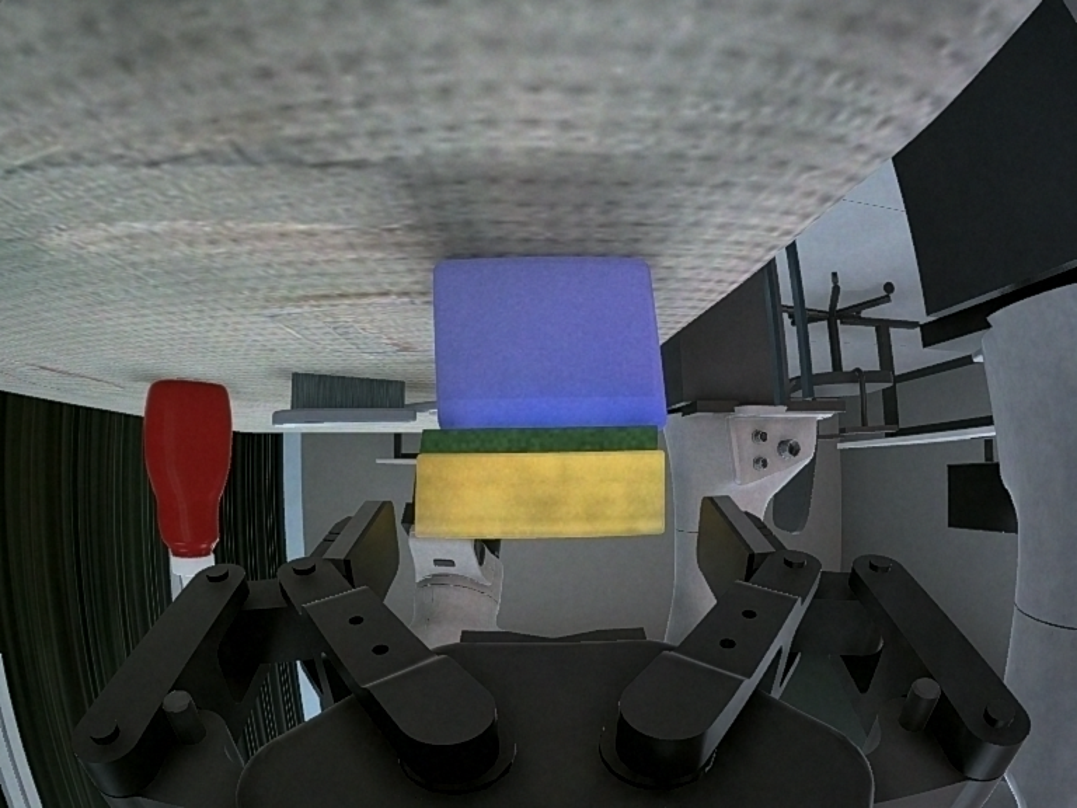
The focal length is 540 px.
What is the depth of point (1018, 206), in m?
0.155
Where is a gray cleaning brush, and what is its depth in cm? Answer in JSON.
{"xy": [310, 404], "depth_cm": 35.0}
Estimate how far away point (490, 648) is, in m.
0.080
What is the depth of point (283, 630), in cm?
9.5
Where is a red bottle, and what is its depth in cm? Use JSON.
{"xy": [183, 487], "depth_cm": 34.7}
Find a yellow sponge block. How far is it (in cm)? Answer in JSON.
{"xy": [512, 463], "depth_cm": 14.5}
